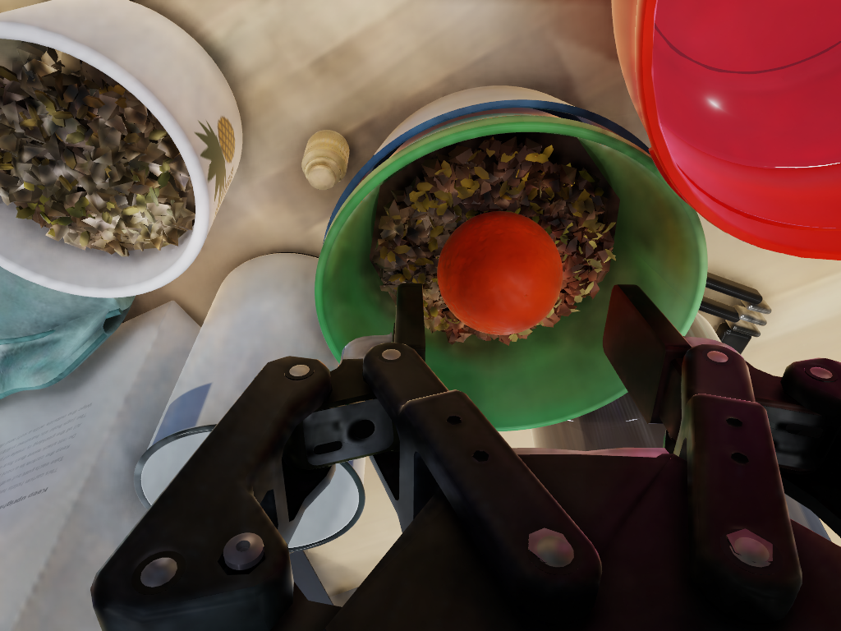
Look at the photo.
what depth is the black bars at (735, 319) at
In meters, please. 0.257 m.
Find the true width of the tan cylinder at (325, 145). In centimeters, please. 1.5 cm.
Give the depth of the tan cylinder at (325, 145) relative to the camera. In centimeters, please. 19.8 cm.
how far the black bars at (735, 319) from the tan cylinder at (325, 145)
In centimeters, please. 19.2 cm.
